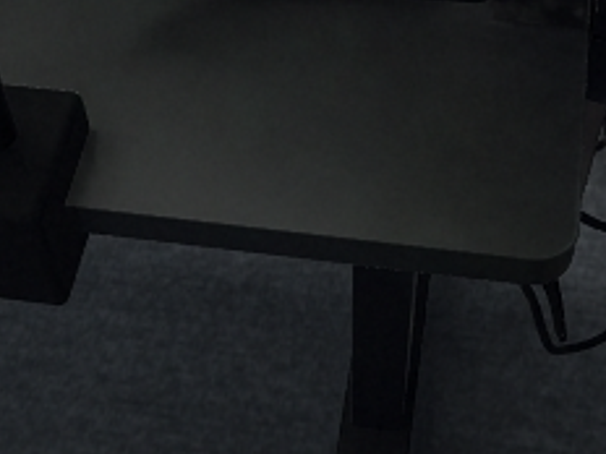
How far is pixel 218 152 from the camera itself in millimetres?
527

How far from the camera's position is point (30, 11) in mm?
577

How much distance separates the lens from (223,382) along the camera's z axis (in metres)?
1.349

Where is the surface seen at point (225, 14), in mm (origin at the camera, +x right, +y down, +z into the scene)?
(-35, -98, 573)

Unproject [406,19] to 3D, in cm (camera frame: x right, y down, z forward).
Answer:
(4.7, -9.5, 56.8)

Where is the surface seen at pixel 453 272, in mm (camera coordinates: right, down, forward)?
(61, 19, 507)

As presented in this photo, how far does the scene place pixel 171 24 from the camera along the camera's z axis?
570 millimetres

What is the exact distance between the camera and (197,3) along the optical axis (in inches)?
22.72

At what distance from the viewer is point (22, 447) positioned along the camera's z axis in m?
1.312

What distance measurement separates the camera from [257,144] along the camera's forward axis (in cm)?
52.8

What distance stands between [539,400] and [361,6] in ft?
2.753

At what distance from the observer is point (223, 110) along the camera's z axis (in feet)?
1.770

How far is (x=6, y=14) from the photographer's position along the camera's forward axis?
1.892 ft
